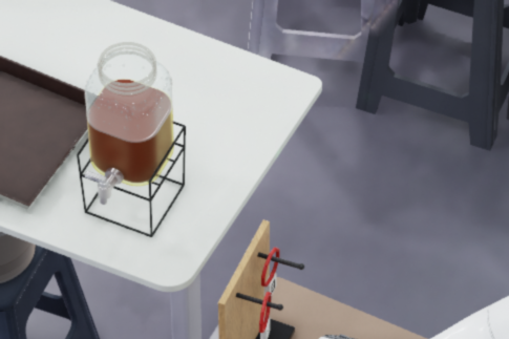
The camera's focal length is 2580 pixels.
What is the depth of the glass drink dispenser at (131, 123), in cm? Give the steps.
Real size: about 15.1 cm
Edges: (87, 123), (173, 123)
Size in the image = 173 - 87 = 86 px
Distance = focal length * real size / size in the image = 2580 * 15.1 / 86 = 453.0 cm
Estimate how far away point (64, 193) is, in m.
4.681
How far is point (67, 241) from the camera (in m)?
4.616
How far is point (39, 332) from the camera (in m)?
5.580
